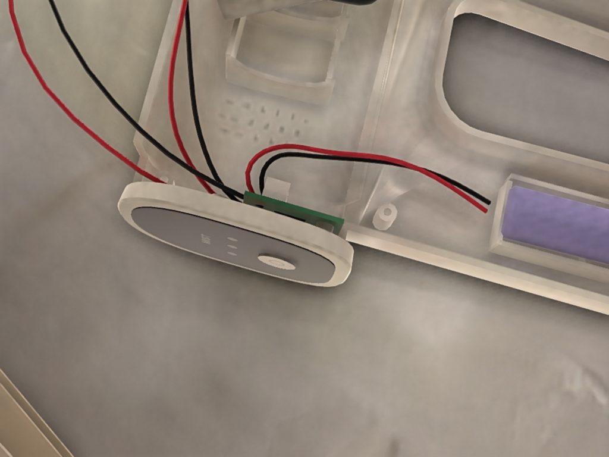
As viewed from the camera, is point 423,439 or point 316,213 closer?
point 316,213

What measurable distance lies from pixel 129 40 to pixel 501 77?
110 mm

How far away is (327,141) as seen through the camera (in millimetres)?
294

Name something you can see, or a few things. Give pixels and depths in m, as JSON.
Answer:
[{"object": "control panel", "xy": [270, 243], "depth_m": 0.246}, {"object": "purple battery", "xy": [559, 216], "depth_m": 0.267}]

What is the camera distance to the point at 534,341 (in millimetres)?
282

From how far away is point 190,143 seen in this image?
0.941 feet

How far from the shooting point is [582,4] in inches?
11.62

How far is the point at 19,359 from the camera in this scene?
27.8cm

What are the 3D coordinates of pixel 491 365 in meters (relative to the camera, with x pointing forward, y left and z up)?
(0.280, -0.051, -0.037)

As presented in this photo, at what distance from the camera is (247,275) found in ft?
0.936

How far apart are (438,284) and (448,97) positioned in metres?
0.056

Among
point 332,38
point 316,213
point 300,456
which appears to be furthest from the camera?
point 332,38

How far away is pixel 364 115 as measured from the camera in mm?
292

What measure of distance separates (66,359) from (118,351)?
0.55 inches

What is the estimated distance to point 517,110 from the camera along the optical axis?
299 millimetres

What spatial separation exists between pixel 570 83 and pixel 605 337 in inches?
2.96

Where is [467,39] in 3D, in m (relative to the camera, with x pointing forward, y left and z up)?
(0.305, -0.049, 0.056)

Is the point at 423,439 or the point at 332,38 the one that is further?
the point at 332,38
